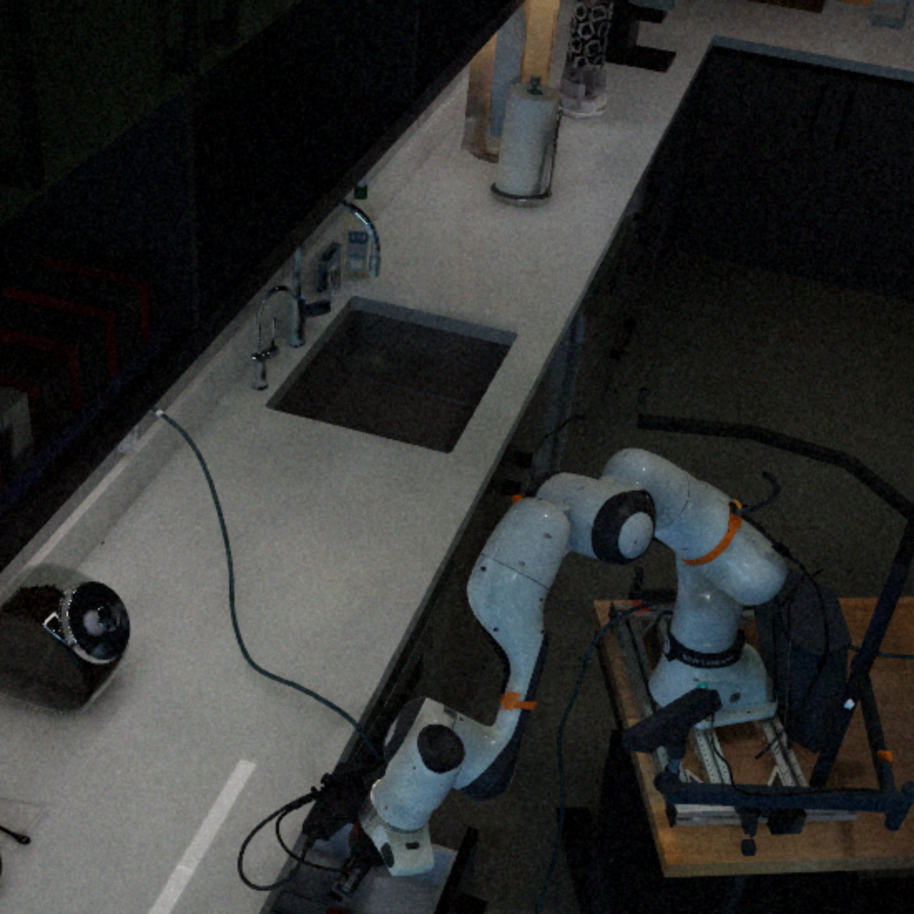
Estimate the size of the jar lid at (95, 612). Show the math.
Physical size ≈ 12.9 cm
Edge pixels: (95, 581), (95, 663)
Apparent size = 663 - 581 = 82 px
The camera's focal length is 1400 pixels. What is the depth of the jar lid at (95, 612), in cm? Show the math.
Distance = focal length × physical size / apparent size = 1400 × 12.9 / 82 = 220.2 cm
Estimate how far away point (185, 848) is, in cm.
202.3
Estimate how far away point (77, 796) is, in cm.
208.1
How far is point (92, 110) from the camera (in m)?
1.50
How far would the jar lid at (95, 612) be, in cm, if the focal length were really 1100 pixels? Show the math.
Distance = focal length × physical size / apparent size = 1100 × 12.9 / 82 = 173.0 cm
